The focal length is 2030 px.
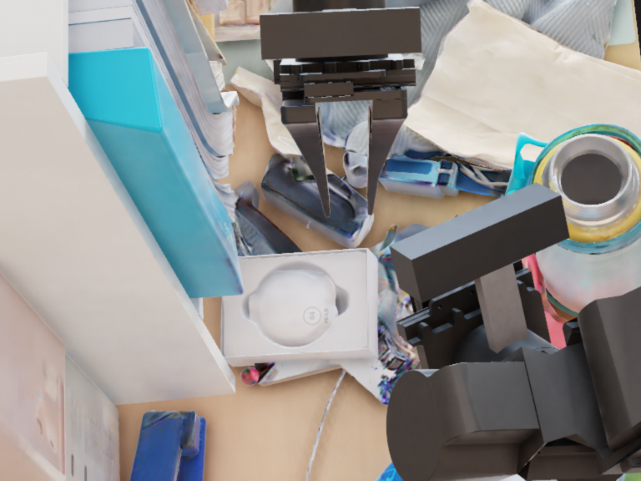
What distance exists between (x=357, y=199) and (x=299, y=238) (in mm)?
54

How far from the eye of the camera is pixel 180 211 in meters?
1.140

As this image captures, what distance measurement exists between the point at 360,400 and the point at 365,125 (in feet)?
0.626

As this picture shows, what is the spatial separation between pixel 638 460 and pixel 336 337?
43.8 cm

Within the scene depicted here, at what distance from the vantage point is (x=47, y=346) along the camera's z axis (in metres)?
1.254

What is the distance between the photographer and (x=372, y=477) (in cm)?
138.2

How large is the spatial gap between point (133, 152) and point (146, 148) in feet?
0.039

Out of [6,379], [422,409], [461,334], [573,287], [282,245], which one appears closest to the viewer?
[422,409]

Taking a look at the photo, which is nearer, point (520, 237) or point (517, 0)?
point (520, 237)

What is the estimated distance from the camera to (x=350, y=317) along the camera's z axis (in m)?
1.381

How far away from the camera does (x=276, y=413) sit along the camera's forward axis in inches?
55.45

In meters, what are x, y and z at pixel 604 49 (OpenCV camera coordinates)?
(0.207, -0.139, 1.473)

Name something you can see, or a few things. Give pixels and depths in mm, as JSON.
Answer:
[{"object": "white round case", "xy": [299, 296], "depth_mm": 1394}, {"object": "white inner box", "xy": [337, 342], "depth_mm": 1379}]

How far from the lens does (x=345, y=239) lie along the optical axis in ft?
4.686

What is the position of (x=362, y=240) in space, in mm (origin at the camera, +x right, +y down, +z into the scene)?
(30, 0, 1447)

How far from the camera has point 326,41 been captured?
1.136m

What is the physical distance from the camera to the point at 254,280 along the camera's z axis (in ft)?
4.610

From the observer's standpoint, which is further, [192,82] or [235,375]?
[235,375]
